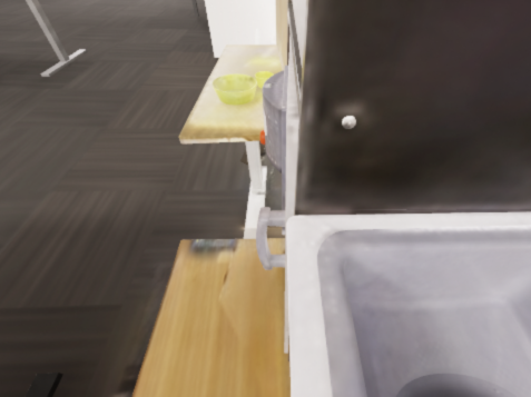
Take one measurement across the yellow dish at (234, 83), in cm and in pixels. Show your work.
Actual span ≈ 10.2 cm
Edge pixels: (213, 89), (255, 89)
Apparent span = 255 - 213 = 42 px
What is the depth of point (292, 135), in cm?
16.0
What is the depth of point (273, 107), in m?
0.254
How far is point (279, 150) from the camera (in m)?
0.282
